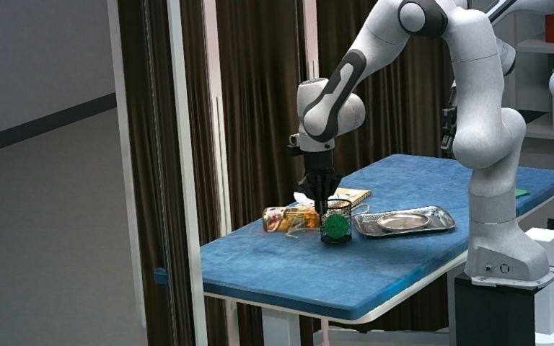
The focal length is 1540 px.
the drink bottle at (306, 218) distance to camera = 4.07 metres
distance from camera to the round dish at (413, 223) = 4.09 metres
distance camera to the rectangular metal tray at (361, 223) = 4.12 metres
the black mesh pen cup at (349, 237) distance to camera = 3.96 metres
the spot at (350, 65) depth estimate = 3.66 metres
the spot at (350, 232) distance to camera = 3.97 metres
